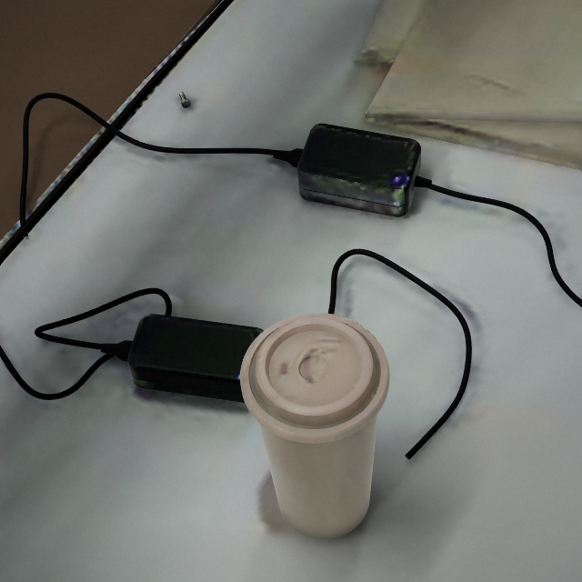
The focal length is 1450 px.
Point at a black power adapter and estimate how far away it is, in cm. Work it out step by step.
Pixel: (190, 371)
Opposite edges: (174, 392), (185, 318)
Apparent size = √((185 - 174)² + (392 - 318)²) = 75 px
Physical size ≈ 5.2 cm
Distance from the camera = focal length × physical size / apparent size = 1450 × 5.2 / 75 = 100.5 cm
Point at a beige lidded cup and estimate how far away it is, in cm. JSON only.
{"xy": [320, 449], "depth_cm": 82.2}
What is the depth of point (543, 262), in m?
1.05
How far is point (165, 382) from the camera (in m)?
0.99
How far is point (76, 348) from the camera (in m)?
1.03
